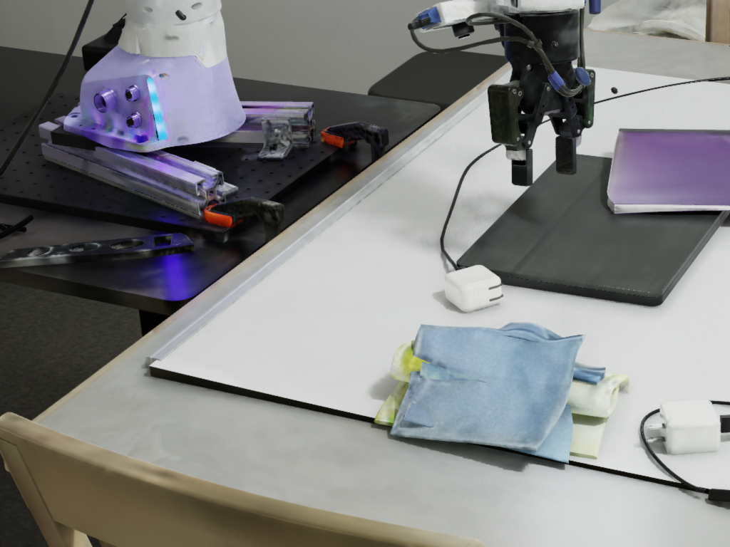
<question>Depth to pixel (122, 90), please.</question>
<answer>around 2.27 metres</answer>
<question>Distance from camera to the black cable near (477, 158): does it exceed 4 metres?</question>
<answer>no</answer>
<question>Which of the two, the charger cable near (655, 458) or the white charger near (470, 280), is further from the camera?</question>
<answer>the white charger</answer>
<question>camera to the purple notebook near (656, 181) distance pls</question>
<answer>around 2.08 metres</answer>
